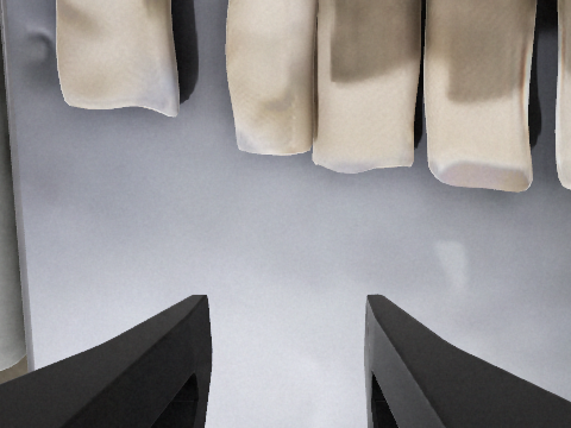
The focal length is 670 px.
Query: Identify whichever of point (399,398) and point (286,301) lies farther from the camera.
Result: Point (286,301) is deeper.
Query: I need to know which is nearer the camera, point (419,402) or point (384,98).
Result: Point (419,402) is nearer the lens.
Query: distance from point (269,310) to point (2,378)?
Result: Around 79.9 centimeters.
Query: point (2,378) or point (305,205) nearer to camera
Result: Point (305,205), it seems.
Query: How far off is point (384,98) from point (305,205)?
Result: I get 3.9 centimeters.
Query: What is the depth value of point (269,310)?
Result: 19.6 centimeters or so.
